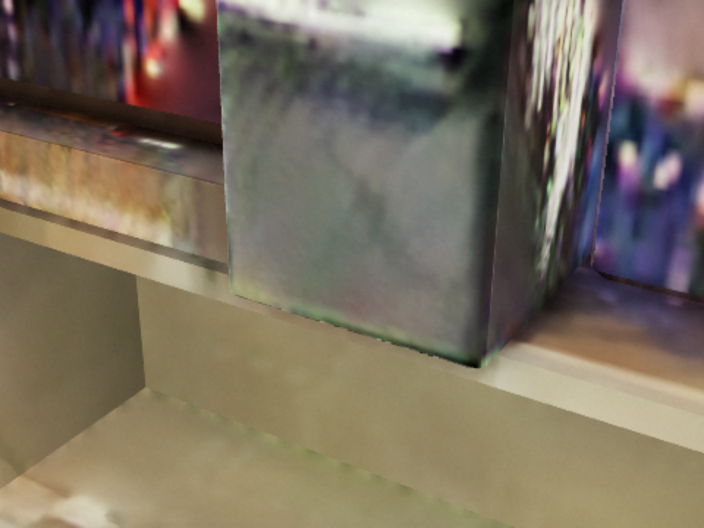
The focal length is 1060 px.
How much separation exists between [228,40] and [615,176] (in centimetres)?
18.4

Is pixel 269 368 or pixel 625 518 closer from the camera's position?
pixel 625 518

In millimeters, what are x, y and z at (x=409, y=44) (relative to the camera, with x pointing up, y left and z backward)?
(81, -21, -392)

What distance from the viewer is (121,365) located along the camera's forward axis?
1177 mm

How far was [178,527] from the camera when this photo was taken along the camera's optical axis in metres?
1.008

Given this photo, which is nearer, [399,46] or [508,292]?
[399,46]

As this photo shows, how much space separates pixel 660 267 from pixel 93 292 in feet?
2.447

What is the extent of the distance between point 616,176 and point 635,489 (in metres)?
0.522

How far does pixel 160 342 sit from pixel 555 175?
31.50 inches

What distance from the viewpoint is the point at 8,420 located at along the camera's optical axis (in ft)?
3.414

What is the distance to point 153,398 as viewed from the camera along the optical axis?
3.959 ft

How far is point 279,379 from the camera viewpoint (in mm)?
1107

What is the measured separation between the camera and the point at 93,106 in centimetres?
57.8

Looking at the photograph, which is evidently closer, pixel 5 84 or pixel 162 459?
pixel 5 84

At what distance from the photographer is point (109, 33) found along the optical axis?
1.765ft

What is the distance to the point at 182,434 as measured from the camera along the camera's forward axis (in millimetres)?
1143

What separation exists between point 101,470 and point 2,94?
0.559 meters

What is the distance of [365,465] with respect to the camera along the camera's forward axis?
1.089 metres

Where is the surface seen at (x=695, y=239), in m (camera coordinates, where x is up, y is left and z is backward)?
(0.011, -0.152, -0.474)

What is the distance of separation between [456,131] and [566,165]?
8.7cm

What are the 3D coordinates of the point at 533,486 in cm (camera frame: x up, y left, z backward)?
(-20.6, -16.8, -98.7)

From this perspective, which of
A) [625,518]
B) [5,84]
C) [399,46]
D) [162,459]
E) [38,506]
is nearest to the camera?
[399,46]

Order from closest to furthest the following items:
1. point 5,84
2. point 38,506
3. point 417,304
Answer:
1. point 417,304
2. point 5,84
3. point 38,506
